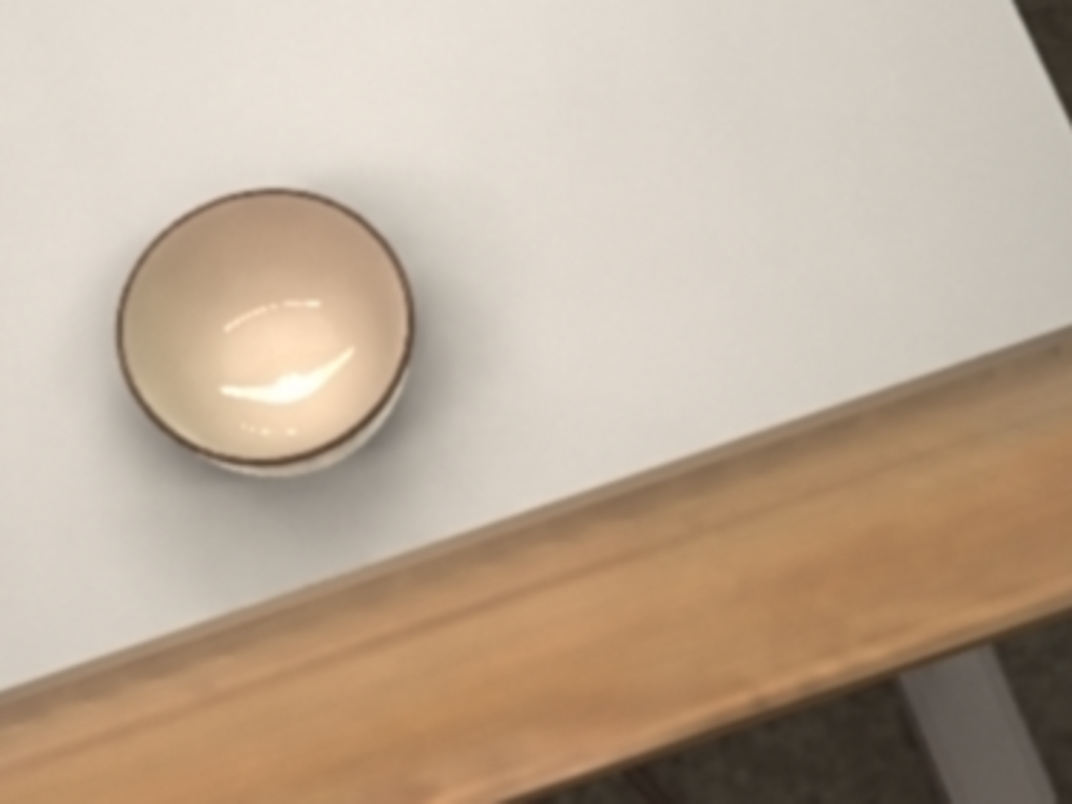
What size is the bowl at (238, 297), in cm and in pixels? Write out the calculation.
Actual size ≈ 11.6 cm
Opposite edges: (116, 332), (412, 332)
Size in the image = 412 - 116 = 296 px
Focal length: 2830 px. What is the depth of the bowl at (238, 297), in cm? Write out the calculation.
Depth = focal length × actual size / size in the image = 2830 × 11.6 / 296 = 110.9 cm
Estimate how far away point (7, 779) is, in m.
1.130
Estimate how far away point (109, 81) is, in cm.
122.5
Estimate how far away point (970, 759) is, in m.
1.640
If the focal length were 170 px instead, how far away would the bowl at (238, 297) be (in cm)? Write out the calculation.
Depth = focal length × actual size / size in the image = 170 × 11.6 / 296 = 6.7 cm
